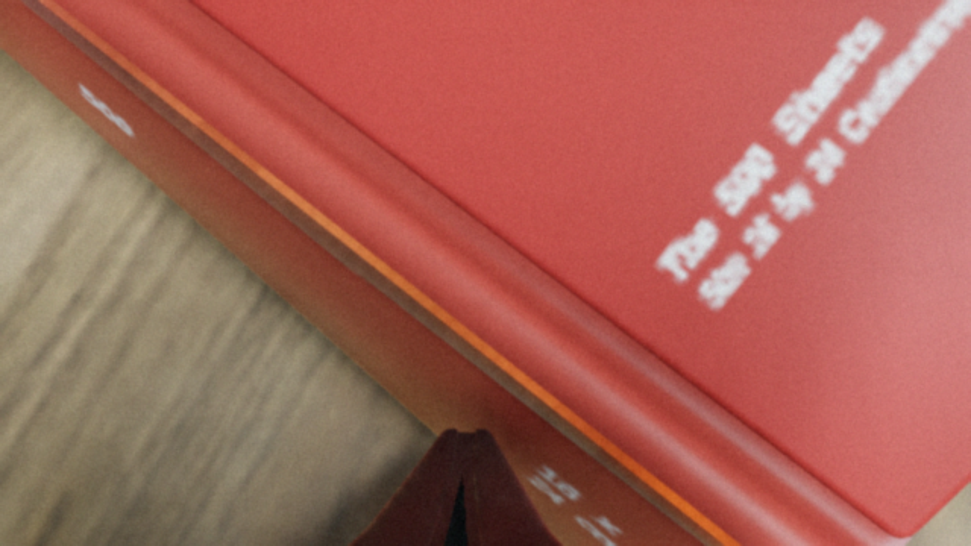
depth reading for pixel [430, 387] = 11.1 cm
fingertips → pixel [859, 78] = 6.2 cm
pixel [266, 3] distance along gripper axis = 3.3 cm
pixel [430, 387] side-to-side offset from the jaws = Left by 0.5 cm
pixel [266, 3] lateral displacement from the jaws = Left by 2.3 cm
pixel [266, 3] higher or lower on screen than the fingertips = Higher
